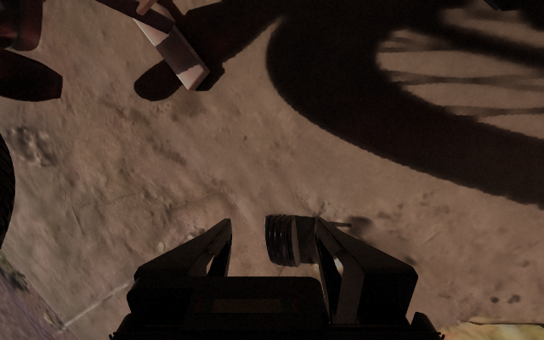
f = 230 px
Prompt: Say whether the arm needs to shift left or right to align with the brown stool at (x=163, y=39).
Response: Left

Prompt: What tool-frame translation puts the tip on the dark ribbed cylinder? Roughly is fine.
Response: 1 cm right, 9 cm down and 10 cm forward

Prompt: Determine whether the spot at (x=187, y=59) is within 50 cm of the end-effector fingertips. (yes/no)
Response: Yes

Prompt: Quick one: lateral offset from the jaws to the spot at (x=160, y=50)? Roughly is fine.
Response: 15 cm left

Prompt: Suppose you drive the end effector forward by 10 cm. Would you still come up short of the brown stool? (yes/no)
Response: Yes

Prompt: Should you shift left or right to be lined up with the spot at (x=36, y=97)?
Response: Left

Prompt: What's the image-vertical offset of the brown stool from the gripper's line in the wrist camera? Roughly is fine.
Response: 14 cm up

Prompt: From this vantage point, how far off is the spot at (x=160, y=50)? Roughly is fine.
Response: 31 cm

